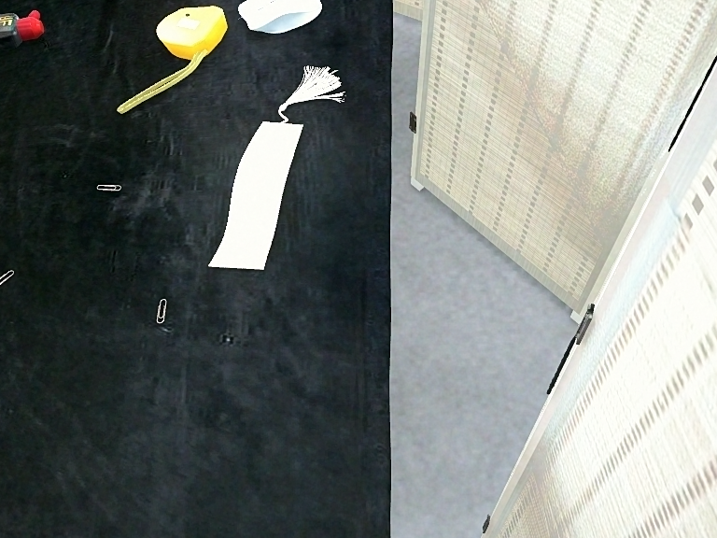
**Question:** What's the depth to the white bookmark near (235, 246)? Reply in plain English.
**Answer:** Depth: 843 millimeters.

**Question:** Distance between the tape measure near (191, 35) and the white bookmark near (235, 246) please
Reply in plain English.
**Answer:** Looks like 319 millimeters.

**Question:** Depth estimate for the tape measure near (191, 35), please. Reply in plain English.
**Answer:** Approximately 995 millimeters.

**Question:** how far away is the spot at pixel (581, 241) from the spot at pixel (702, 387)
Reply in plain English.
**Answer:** roughly 978 millimeters

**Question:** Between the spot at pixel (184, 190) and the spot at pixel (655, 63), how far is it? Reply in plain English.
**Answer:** Straight line: 668 millimeters.

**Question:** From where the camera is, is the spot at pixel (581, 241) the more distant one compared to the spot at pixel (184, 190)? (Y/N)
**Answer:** Y

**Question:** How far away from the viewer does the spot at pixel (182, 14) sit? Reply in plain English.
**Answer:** Looks like 1020 millimeters.

